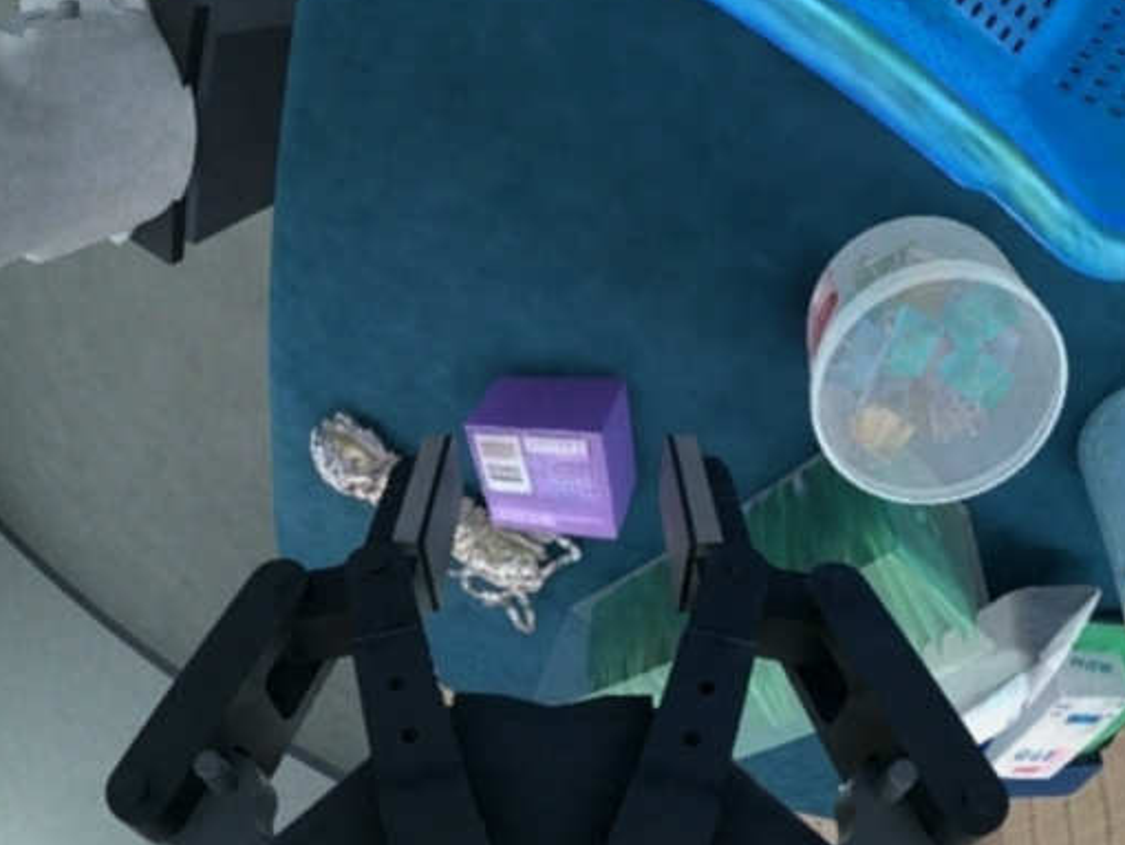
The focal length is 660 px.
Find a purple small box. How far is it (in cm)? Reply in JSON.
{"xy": [576, 475], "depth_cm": 30.1}
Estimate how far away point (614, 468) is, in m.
0.31
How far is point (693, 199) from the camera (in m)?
0.28
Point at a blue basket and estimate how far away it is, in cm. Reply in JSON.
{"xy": [1101, 195], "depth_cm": 14.7}
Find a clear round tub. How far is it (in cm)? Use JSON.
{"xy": [834, 283], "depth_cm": 24.5}
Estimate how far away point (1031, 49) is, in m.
0.20
